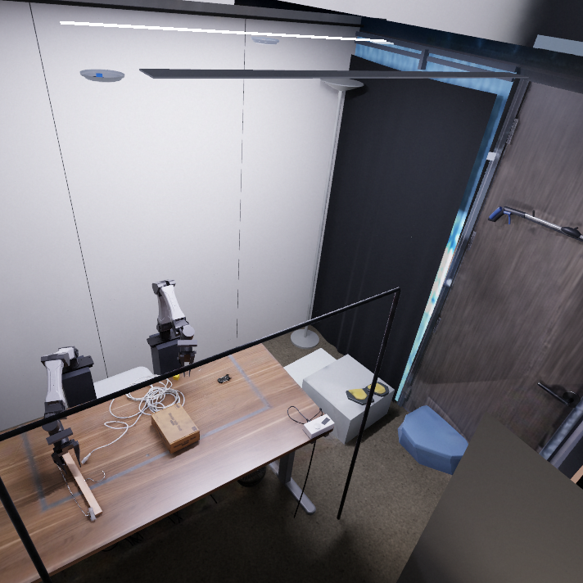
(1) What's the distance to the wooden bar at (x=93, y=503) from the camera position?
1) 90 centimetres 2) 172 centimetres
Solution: 2
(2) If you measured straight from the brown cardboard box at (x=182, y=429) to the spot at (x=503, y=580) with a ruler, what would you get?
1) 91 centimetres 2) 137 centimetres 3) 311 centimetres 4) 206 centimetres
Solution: 2
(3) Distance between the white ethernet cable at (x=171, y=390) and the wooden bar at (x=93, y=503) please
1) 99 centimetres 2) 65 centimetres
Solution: 2
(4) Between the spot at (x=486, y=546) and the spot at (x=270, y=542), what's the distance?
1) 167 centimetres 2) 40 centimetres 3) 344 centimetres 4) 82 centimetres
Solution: 1
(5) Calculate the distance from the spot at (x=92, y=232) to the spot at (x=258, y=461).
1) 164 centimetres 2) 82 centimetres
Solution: 1
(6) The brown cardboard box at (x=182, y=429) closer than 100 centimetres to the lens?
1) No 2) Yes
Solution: 1
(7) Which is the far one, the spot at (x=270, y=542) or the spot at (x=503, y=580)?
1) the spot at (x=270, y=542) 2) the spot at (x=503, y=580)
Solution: 1
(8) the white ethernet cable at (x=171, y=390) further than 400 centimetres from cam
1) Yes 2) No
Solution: 2
